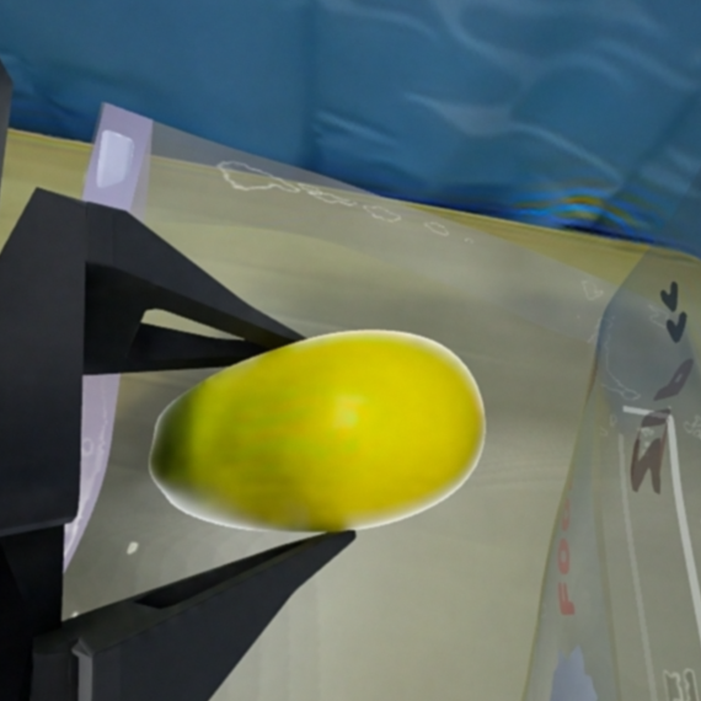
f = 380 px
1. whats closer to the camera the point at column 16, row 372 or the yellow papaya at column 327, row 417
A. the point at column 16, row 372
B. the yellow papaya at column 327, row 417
A
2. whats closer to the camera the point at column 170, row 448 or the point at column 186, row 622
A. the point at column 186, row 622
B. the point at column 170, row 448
A
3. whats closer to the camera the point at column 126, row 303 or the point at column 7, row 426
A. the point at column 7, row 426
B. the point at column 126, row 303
A
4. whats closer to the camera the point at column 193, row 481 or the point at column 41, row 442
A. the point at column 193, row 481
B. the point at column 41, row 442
B
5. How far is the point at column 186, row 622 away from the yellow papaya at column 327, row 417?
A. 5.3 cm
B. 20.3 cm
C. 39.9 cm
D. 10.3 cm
A
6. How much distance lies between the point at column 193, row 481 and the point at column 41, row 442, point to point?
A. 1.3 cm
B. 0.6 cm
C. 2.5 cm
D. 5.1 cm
D
